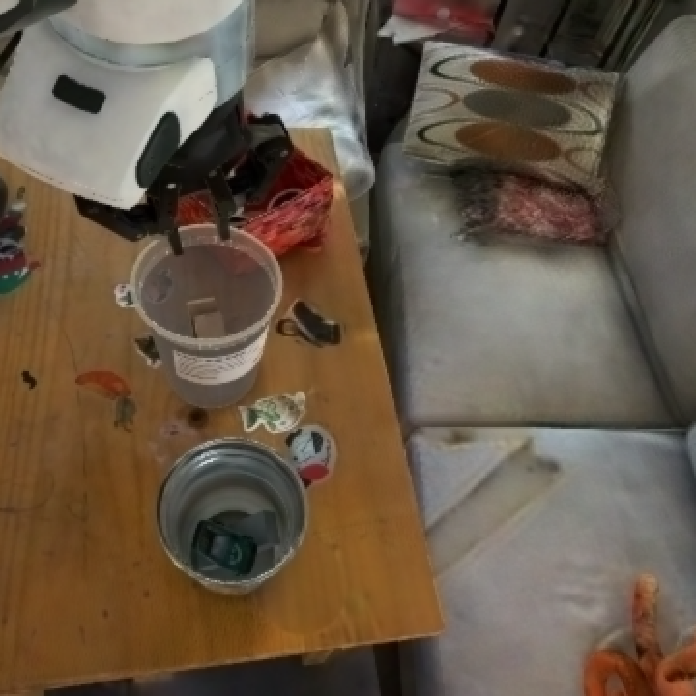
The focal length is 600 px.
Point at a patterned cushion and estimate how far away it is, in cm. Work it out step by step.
Position in the image: (488, 126)
Edges: (414, 96), (606, 132)
Apparent span = √((606 − 414)² + (132 − 96)²) = 195 px
Real span ≈ 46.5 cm
Depth = focal length × real span ÷ apparent span = 600 × 46.5 ÷ 195 = 143.1 cm
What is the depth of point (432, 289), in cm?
140.8
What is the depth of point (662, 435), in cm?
122.8
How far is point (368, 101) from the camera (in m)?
1.889
